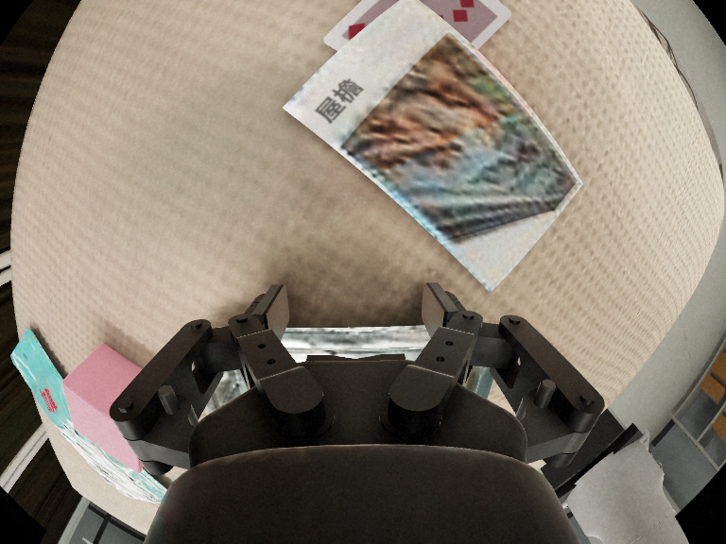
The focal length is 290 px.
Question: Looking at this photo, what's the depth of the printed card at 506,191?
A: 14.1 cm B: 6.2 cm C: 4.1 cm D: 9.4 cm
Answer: A

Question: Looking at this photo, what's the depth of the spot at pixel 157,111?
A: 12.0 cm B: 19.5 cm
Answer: A

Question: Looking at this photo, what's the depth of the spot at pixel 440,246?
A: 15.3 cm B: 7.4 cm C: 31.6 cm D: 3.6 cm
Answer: A

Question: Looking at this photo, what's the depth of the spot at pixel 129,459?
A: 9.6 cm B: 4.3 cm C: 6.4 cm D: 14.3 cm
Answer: D

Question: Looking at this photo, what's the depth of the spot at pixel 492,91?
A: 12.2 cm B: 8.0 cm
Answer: A

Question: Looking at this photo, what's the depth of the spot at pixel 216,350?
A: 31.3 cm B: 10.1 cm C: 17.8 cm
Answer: B

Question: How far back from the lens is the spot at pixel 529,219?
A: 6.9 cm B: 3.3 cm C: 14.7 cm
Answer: C

